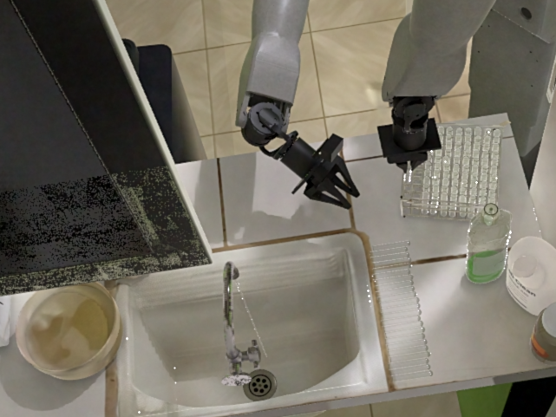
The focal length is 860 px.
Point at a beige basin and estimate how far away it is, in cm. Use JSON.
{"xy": [88, 340], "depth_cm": 156.5}
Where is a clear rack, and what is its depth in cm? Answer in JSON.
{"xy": [491, 185], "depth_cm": 160.3}
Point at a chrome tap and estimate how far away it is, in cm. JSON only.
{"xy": [235, 374], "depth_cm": 134.8}
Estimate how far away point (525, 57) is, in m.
1.68
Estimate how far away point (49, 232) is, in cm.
91.3
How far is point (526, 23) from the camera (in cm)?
150.9
